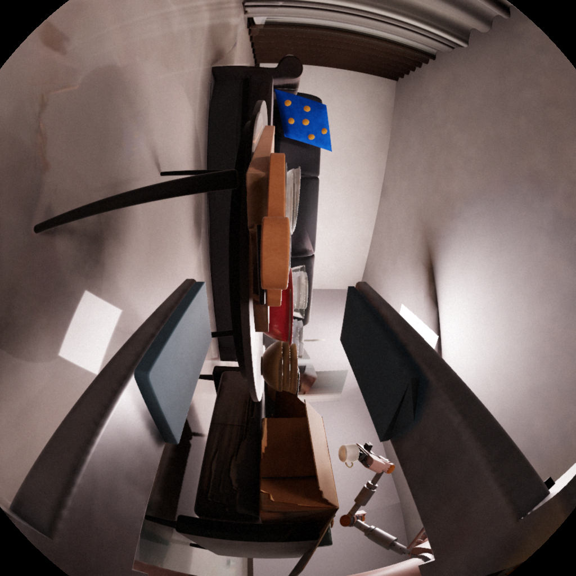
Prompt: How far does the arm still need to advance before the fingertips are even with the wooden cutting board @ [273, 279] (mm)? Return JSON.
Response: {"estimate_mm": 56}

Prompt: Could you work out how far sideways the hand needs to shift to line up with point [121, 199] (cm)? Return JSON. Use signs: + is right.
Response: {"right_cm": -22.6}

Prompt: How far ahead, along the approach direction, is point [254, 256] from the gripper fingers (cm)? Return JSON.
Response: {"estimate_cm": 23.0}

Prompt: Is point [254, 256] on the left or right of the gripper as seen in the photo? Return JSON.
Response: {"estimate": "left"}

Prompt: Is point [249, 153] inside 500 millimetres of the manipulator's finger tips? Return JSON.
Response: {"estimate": true}

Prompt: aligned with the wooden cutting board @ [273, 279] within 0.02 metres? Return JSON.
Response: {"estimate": true}

